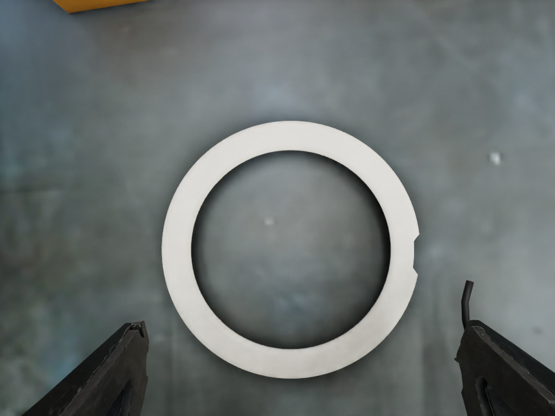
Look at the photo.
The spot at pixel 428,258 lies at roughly 0.130 m from the camera.
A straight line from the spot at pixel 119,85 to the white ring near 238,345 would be 0.099 m long.
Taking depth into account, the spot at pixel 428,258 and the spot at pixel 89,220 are 0.123 m apart.
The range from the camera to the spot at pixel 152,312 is 0.131 m.
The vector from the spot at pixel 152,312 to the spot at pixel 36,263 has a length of 0.045 m.
